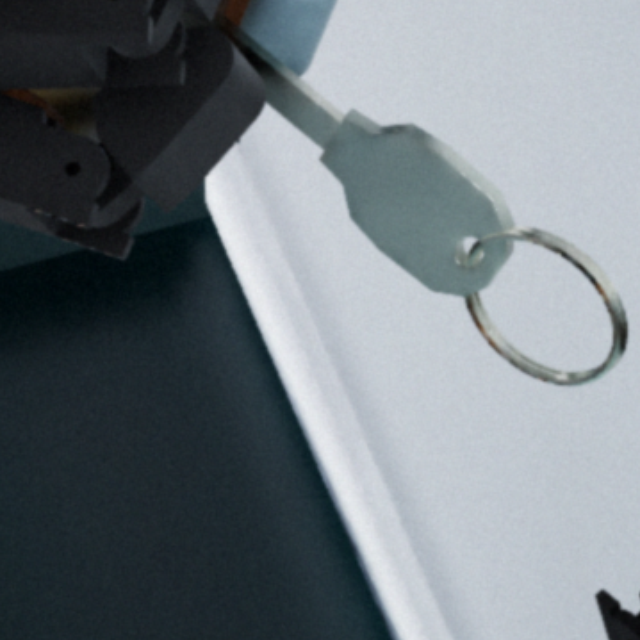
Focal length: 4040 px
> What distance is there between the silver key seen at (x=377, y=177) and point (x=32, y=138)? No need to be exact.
Approximately 6 centimetres
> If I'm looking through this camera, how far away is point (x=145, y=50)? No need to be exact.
Approximately 62 centimetres
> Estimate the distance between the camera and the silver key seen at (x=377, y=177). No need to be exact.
Approximately 65 centimetres
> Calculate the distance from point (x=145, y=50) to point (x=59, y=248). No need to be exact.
Approximately 138 centimetres
